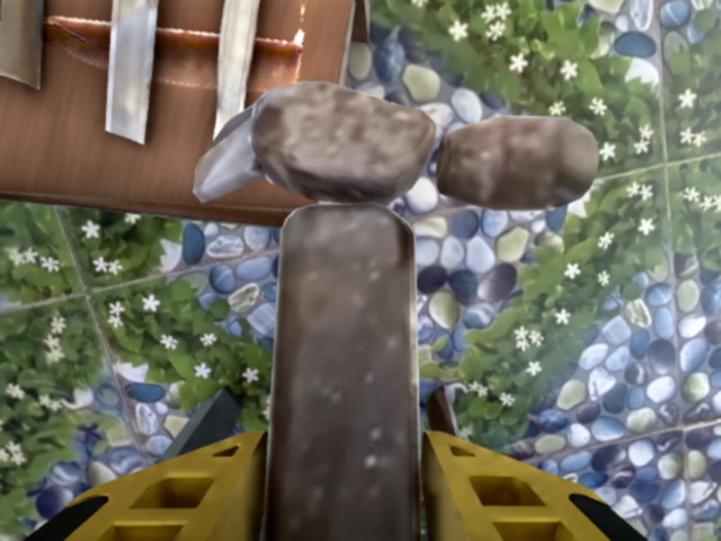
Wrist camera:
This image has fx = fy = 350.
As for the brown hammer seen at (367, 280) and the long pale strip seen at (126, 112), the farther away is the long pale strip.
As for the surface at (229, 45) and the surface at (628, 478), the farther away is the surface at (628, 478).
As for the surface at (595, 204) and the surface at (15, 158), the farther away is the surface at (595, 204).
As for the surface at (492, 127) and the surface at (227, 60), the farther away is the surface at (227, 60).
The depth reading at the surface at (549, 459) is 54.5 centimeters.
